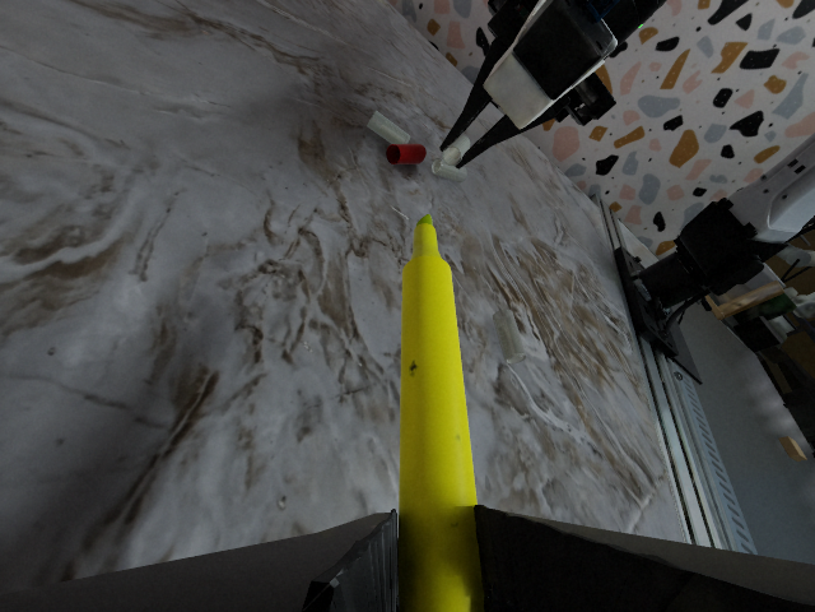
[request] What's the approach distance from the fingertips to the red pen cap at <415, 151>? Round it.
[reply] 9 in.
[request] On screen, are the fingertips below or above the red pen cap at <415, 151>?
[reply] Below.
